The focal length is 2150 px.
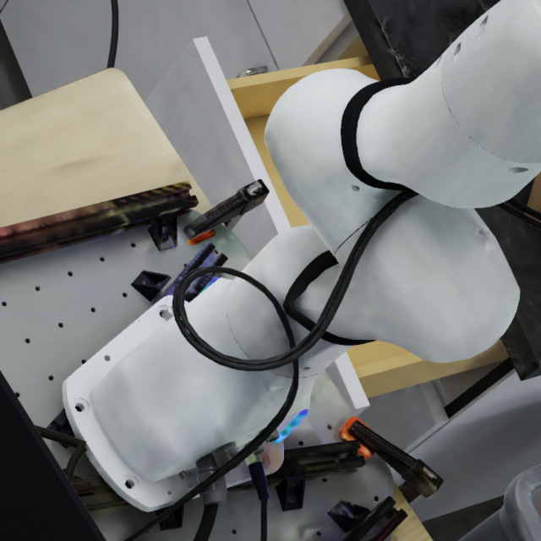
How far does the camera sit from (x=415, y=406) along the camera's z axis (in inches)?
94.71

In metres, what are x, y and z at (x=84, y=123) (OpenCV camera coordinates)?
(-0.179, -0.141, 2.064)

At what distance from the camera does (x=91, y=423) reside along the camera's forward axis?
1862mm

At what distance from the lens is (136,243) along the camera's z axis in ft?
6.620

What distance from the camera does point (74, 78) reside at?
9.552ft

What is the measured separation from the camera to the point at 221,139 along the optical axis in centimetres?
224.5

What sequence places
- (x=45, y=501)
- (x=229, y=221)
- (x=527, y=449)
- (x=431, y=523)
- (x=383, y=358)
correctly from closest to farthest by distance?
(x=45, y=501), (x=229, y=221), (x=383, y=358), (x=527, y=449), (x=431, y=523)

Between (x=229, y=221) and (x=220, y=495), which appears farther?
(x=229, y=221)

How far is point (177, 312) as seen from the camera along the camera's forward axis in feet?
5.317

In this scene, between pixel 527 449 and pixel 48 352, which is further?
pixel 527 449

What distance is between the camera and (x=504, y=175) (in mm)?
1519

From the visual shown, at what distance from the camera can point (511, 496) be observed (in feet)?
7.587

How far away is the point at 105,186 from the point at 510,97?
2.197 ft

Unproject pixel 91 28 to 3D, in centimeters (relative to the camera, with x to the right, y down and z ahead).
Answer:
(-23.7, -32.1, 284.7)

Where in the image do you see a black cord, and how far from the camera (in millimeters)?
(115, 5), 2253 millimeters

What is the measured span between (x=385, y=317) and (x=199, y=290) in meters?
0.374

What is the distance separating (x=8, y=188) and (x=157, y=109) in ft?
1.256

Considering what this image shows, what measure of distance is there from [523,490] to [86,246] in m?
0.607
